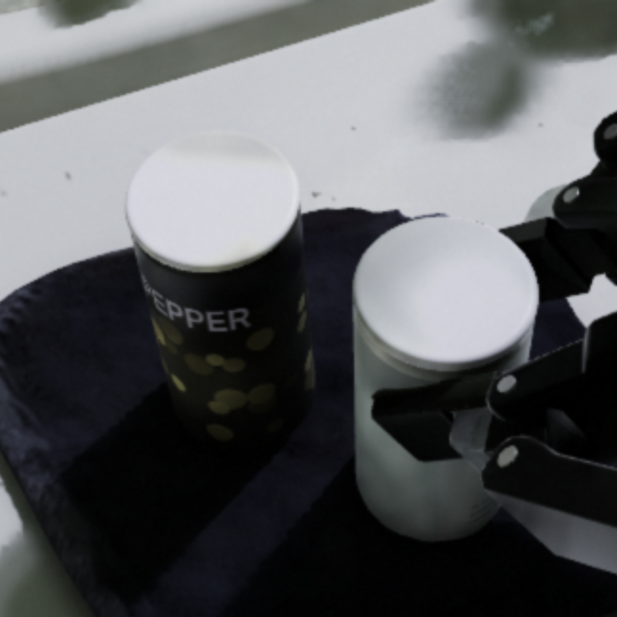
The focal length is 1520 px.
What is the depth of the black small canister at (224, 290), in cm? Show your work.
Actual size ≈ 4.0 cm
Opposite edges: (147, 297), (306, 283)
Size in the image = √((306 − 147)² + (297 − 283)²) = 160 px
Distance = focal length × actual size / size in the image = 1520 × 4.0 / 160 = 38.0 cm
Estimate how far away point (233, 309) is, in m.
0.365
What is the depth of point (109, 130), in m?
0.498
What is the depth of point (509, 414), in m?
0.316
